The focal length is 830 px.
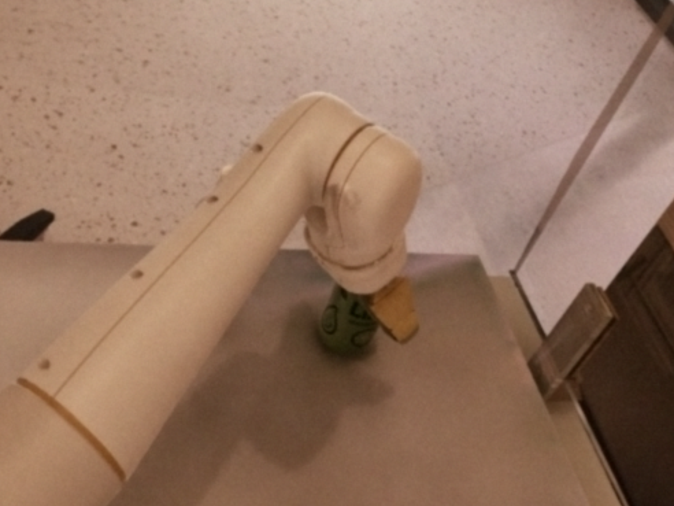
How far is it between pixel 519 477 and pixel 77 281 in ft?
1.709

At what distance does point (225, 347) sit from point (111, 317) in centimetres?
39.4

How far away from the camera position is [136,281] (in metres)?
0.531

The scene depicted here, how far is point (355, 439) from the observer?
2.834ft

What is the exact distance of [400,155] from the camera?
598mm

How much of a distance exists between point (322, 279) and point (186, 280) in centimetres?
48.0

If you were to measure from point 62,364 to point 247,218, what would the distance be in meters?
0.156

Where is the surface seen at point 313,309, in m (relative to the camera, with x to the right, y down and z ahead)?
(-0.028, 0.066, 0.969)

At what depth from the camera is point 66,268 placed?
911 millimetres

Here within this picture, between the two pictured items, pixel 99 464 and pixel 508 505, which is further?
pixel 508 505

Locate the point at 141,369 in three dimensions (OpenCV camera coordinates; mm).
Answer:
(-115, 69, 496)

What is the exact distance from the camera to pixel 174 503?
0.764 meters

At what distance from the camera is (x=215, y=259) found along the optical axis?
0.548 meters

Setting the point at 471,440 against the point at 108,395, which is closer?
the point at 108,395

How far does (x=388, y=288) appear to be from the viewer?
2.550ft

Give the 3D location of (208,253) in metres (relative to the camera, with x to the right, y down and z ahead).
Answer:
(-0.084, 0.000, 0.548)

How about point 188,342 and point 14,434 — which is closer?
point 14,434

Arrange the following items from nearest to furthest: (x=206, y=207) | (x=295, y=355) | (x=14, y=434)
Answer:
(x=14, y=434) → (x=206, y=207) → (x=295, y=355)

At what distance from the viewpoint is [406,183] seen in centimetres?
60.3

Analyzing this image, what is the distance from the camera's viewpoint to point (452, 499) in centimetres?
84.7

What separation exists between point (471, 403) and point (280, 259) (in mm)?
285

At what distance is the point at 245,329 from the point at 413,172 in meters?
0.380

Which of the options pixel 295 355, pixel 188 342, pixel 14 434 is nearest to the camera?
pixel 14 434
